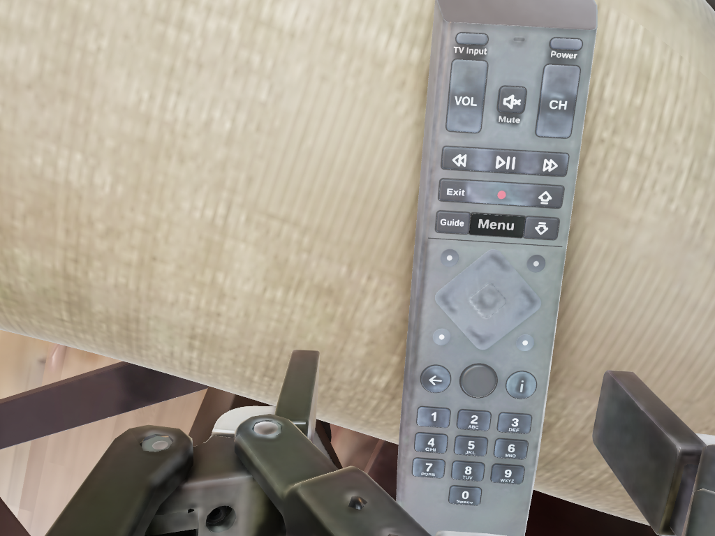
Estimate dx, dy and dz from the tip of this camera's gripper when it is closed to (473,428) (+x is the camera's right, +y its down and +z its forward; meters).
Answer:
(0.011, 0.021, 0.030)

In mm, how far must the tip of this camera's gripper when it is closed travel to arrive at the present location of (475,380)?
28

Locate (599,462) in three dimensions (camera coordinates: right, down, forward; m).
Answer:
(0.098, 0.078, 0.246)

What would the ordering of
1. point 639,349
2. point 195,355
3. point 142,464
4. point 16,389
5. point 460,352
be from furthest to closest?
point 16,389 > point 195,355 > point 639,349 > point 460,352 > point 142,464

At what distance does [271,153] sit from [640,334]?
140mm

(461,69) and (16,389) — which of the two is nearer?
(461,69)

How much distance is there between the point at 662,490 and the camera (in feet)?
0.415

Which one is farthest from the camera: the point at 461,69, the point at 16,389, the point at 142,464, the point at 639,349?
the point at 16,389

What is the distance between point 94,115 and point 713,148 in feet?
0.646

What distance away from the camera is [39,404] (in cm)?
99.7

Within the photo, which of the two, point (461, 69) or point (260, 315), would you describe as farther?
point (260, 315)

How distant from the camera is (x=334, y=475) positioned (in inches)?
3.66

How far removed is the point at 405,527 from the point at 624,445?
8.3 cm

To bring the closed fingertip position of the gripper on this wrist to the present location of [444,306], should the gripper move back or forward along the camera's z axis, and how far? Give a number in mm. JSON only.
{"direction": "forward", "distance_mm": 21}

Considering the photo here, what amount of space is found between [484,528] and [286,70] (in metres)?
0.164

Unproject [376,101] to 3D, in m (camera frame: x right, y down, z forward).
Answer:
(0.006, -0.051, 0.188)

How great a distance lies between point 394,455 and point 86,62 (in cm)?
91.4

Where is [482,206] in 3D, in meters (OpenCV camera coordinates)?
(0.037, -0.018, 0.179)

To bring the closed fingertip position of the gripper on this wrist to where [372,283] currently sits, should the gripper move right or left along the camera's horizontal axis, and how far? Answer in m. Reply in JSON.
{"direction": "left", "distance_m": 0.021}

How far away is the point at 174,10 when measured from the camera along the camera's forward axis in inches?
6.99

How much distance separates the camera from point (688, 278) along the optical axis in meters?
0.204

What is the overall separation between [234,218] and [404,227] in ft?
0.180

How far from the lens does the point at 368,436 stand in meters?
1.152

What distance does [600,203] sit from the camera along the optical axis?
19.8 centimetres

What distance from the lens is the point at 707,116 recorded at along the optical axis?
201 millimetres

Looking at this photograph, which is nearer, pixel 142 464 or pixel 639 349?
pixel 142 464

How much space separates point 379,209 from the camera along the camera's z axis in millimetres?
196
